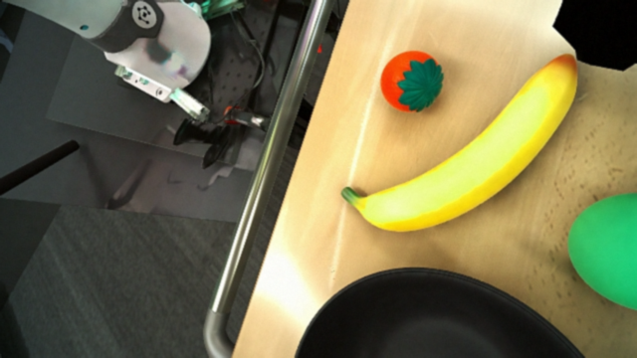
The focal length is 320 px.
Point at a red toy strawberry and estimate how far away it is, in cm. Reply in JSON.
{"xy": [417, 87], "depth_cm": 22.7}
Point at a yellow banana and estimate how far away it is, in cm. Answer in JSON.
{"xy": [517, 140], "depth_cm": 19.7}
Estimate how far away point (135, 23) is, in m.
0.445
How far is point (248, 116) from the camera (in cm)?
47.3
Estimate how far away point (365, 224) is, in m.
0.265
